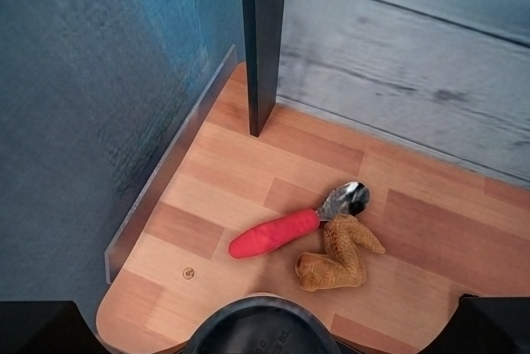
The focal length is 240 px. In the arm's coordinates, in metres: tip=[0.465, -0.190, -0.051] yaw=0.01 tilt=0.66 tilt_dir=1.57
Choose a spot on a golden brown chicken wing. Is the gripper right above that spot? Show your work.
Golden brown chicken wing: at (322, 268)
Going straight down, the gripper lands at: (263, 331)
Gap right in the image ≈ 0.043 m
Gap up in the image ≈ 0.038 m
Image right, in the arm's axes = (cos(yaw), sin(yaw)) = (cos(0.01), sin(0.01)) = (1.000, 0.010)
Image up, in the arm's axes = (-sin(yaw), cos(yaw)) = (-0.010, 1.000)
Move = gap right × image right + gap up × image up = 0.043 × (1.000, 0.010) + 0.038 × (-0.010, 1.000) = (0.043, 0.038) m
Goal = tip + move = (0.465, -0.190) + (0.043, 0.038) = (0.508, -0.152) m
Length of the move = √(0.043² + 0.038²) = 0.057 m
Lined up (within 0.02 m)? 0.057 ≥ 0.02, so no
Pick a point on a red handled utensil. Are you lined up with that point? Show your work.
Red handled utensil: at (346, 204)
Going straight down, the gripper lands at: (263, 331)
Gap right in the image ≈ 0.074 m
Gap up in the image ≈ 0.091 m
Image right, in the arm's axes = (cos(yaw), sin(yaw)) = (cos(0.01), sin(0.01)) = (1.000, 0.010)
Image up, in the arm's axes = (-sin(yaw), cos(yaw)) = (-0.010, 1.000)
Move = gap right × image right + gap up × image up = 0.074 × (1.000, 0.010) + 0.091 × (-0.010, 1.000) = (0.073, 0.092) m
Goal = tip + move = (0.465, -0.190) + (0.073, 0.092) = (0.538, -0.098) m
Length of the move = √(0.073² + 0.092²) = 0.117 m
Lined up (within 0.02 m)? 0.117 ≥ 0.02, so no
